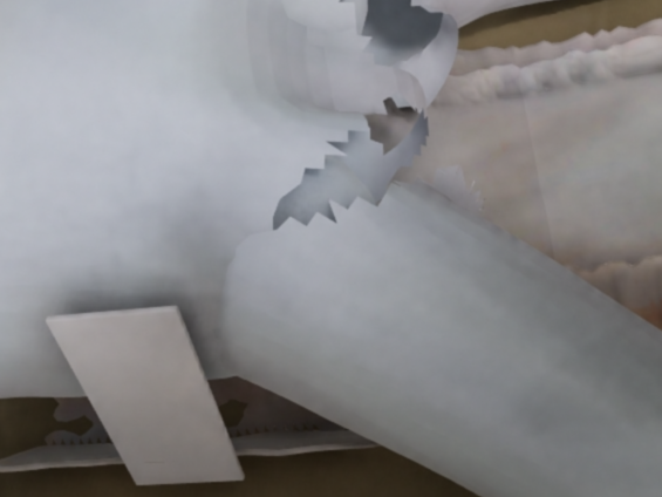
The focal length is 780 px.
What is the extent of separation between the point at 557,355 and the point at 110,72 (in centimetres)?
12.6

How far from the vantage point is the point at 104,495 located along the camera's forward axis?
9.17 inches

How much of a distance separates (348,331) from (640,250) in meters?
0.117

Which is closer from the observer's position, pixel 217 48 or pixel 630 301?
pixel 217 48

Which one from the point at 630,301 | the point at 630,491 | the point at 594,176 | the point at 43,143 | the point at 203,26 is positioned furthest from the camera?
the point at 594,176

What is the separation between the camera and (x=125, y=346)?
172mm

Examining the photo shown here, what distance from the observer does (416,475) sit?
223mm

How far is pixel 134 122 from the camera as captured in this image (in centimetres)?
18.5

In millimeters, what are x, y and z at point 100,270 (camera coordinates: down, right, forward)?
(5, -53, 176)

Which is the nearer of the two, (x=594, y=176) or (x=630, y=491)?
(x=630, y=491)

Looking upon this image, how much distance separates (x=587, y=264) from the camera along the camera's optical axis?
242 mm

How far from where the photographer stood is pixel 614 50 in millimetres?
273

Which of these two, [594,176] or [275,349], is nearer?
[275,349]

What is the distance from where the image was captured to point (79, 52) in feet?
0.640

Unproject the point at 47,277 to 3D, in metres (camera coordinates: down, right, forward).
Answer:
(0.007, -0.065, 0.176)

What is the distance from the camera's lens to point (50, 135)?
0.600ft

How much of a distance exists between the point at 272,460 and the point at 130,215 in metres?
0.095

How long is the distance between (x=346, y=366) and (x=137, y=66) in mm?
92

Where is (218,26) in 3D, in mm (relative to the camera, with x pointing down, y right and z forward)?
(-59, -30, 203)

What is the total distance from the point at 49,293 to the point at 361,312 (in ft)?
0.236

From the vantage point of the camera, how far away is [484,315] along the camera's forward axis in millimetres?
166

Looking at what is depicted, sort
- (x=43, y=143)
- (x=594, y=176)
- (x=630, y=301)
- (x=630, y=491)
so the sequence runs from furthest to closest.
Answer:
1. (x=594, y=176)
2. (x=630, y=301)
3. (x=43, y=143)
4. (x=630, y=491)

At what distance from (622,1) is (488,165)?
10.6cm
